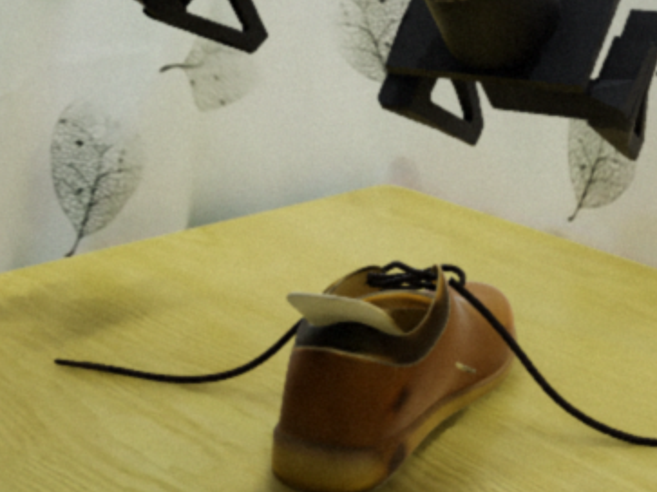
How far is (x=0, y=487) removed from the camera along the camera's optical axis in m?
0.850

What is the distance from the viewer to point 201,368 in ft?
3.304

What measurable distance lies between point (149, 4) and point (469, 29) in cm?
35.6

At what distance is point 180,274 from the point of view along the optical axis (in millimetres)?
1185

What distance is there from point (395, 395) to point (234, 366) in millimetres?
204

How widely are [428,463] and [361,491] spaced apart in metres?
0.057

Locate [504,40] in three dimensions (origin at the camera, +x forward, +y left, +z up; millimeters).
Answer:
(694, -80, 94)

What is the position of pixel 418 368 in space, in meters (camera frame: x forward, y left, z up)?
(0.845, -0.050, -0.067)

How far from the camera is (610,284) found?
1.151 meters

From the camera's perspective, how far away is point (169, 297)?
3.725 ft

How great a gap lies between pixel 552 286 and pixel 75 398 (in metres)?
0.382

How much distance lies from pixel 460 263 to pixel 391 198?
0.618 ft

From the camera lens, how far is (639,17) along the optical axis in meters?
0.731

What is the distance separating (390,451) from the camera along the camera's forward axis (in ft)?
2.764

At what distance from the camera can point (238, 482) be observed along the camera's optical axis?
0.852 meters

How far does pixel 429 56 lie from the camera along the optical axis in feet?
2.391

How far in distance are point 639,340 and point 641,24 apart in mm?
363

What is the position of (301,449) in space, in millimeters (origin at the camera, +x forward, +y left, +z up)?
(825, 15, -109)
